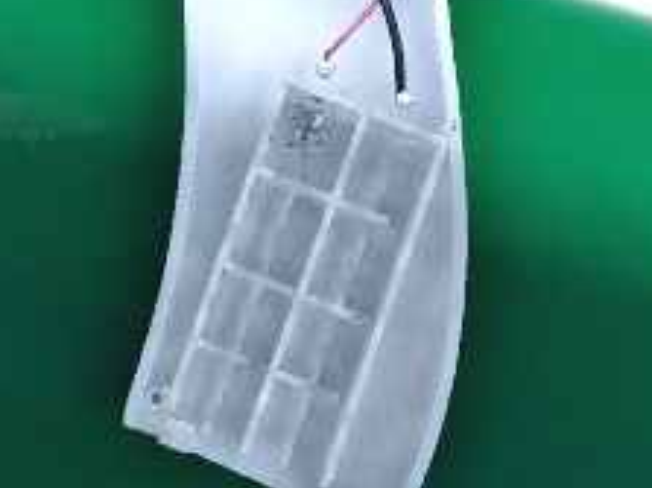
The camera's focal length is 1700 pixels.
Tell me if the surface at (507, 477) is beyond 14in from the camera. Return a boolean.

False

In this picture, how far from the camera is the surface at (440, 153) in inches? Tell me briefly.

8.9in from the camera.

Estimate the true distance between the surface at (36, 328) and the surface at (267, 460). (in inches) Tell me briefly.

Estimated: 1.5in.

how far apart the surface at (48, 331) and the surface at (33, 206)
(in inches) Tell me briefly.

My estimate is 0.7in.

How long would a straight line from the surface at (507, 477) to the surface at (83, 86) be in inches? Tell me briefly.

I get 3.2in.

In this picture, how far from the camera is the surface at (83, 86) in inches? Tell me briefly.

9.5in, roughly.

